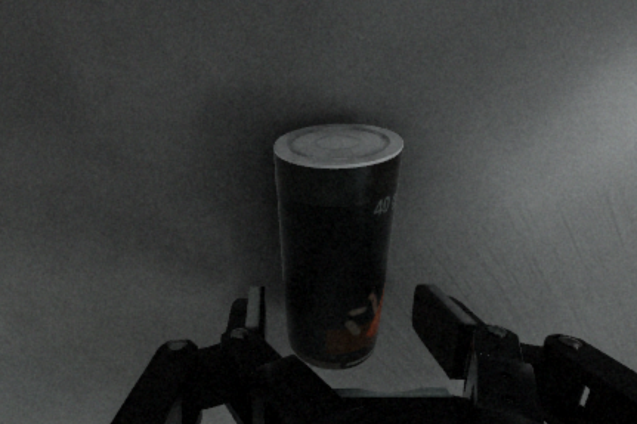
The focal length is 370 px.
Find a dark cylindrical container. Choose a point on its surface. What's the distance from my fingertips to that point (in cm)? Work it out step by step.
Where the fingertips would meet: at (337, 299), depth ≈ 16.7 cm
Dark cylindrical container: at (328, 322), depth ≈ 13.8 cm
Forward = object depth − fingertip depth = 13.8 − 16.7 = -2.9 cm
Right of the fingertips ≈ -0.8 cm
Down from the fingertips ≈ 0.5 cm
Distance = √(forward² + right² + down²) = √((-2.9)² + (-0.8)² + 0.5²) = 3.0 cm
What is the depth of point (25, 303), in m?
0.187
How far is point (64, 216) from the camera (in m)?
0.159
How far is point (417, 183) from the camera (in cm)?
15.0
